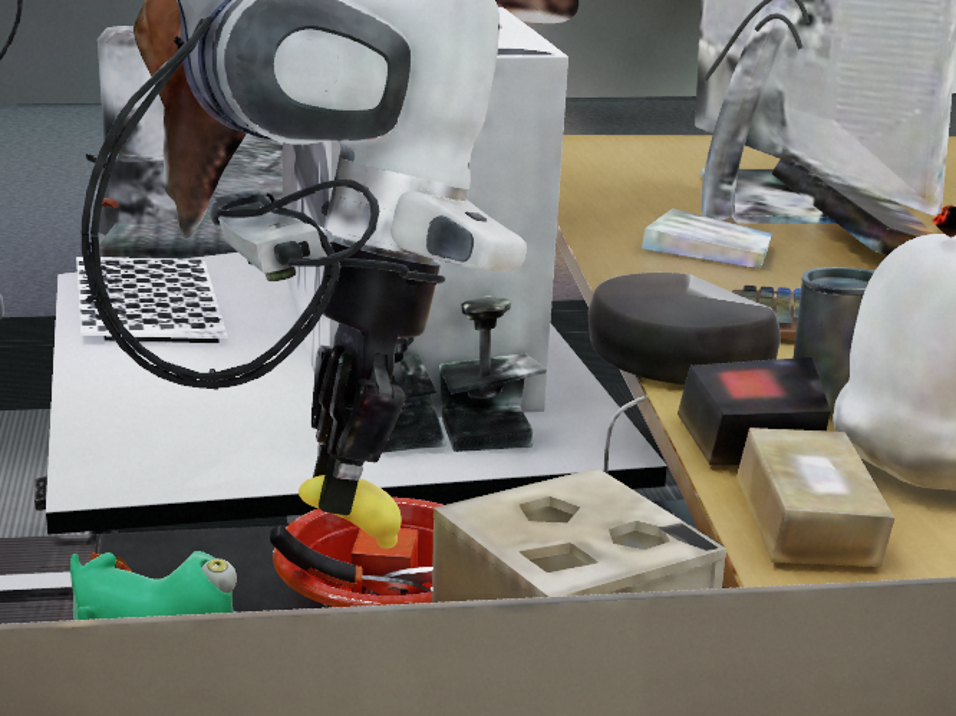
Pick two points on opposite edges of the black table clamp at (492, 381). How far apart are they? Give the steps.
Physical span ≈ 16.6 cm
Opposite edges: (488, 295), (496, 449)
Span in pixels = √((496 - 488)² + (449 - 295)²) = 154 px
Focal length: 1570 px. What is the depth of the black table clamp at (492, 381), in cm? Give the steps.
Depth = focal length · physical span / span in pixels = 1570 · 16.6 / 154 = 169.2 cm
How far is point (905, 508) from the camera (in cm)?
133.2
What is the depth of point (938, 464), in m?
1.319
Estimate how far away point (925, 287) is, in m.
1.320
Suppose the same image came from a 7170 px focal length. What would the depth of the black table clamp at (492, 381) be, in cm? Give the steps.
Depth = focal length · physical span / span in pixels = 7170 · 16.6 / 154 = 772.9 cm
